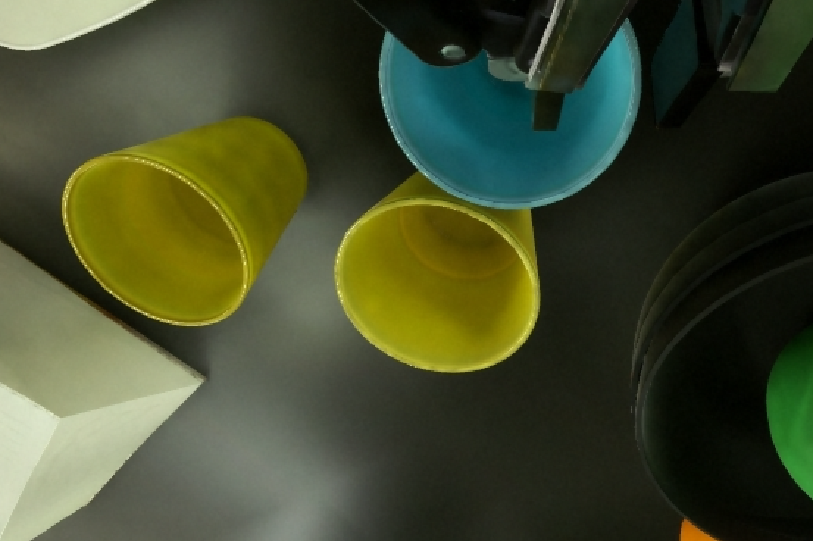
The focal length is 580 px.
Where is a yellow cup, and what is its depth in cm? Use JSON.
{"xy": [482, 300], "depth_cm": 25.8}
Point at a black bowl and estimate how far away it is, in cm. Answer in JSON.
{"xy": [706, 259], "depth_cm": 20.0}
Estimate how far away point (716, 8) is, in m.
0.122
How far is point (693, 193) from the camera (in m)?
0.262
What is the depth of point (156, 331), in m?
0.375
